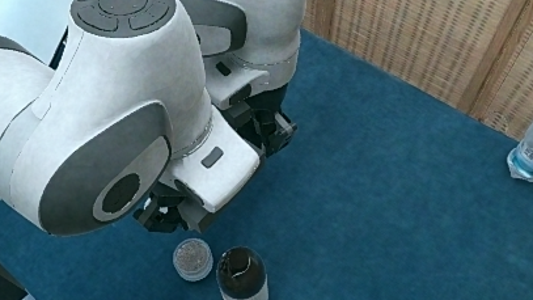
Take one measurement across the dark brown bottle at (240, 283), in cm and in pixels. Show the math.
Real span: about 6.0 cm
Opposite edges: (220, 287), (267, 280)
Apparent span = sqrt((267 - 220)^2 + (287 - 280)^2) = 48 px
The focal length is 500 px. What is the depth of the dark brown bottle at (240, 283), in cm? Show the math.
Distance from the camera = focal length * real span / apparent span = 500 * 6.0 / 48 = 62.5 cm
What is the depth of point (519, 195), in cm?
83.5
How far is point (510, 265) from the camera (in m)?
0.770
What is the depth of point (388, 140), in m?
0.905
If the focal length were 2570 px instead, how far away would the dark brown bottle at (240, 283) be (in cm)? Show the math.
Distance from the camera = focal length * real span / apparent span = 2570 * 6.0 / 48 = 321.2 cm
